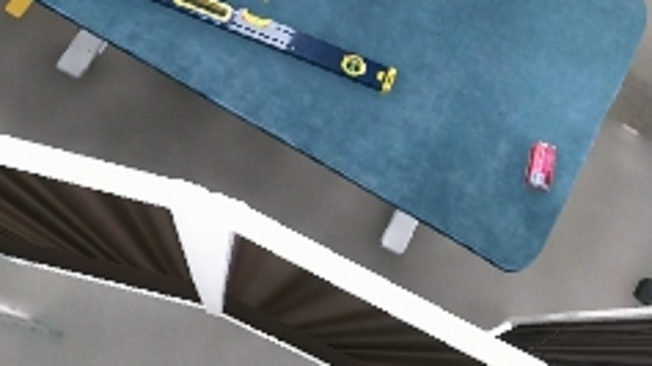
[request] Is point (265, 26) more distant from the camera than 32 inches? Return a boolean.
[reply] true
[request] So how far away from us is point (262, 20) in this picture? A rough figure will do. Say it as you would aloud.
[reply] sixty-three inches
[request] How much distance separates the camera from point (185, 207)? A rough figure will do. Say it as you would aloud.
[reply] twenty-one inches
[request] how far past point (482, 345) is point (392, 240), depth-wise
A rough figure will do. Say it as you would aloud.
[reply] sixty-nine inches
